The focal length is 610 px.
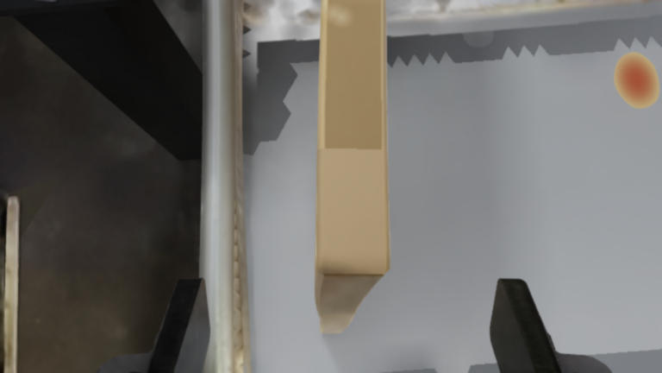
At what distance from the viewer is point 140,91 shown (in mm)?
1005

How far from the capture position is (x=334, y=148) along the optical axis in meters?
0.174

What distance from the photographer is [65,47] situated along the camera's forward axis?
2.764 ft

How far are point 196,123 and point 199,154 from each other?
0.206 meters

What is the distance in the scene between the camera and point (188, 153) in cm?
135.0

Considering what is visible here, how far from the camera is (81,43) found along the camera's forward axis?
83.3 centimetres

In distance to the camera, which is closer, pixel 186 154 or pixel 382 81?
pixel 382 81

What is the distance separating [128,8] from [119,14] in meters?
0.037

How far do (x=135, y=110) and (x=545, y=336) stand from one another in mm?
1037

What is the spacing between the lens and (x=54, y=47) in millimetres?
840

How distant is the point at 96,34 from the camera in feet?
2.658

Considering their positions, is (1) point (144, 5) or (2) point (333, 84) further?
(1) point (144, 5)

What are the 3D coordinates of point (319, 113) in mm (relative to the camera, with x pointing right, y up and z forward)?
(-3, 21, 179)

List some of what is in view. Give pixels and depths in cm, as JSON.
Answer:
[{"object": "long beige bar", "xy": [354, 83], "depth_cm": 18.0}]

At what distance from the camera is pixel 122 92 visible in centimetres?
100.4

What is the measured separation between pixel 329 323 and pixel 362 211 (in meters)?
0.226

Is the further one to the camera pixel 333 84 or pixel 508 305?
pixel 333 84

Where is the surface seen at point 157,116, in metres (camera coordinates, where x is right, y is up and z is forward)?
(-0.320, 0.128, 1.121)
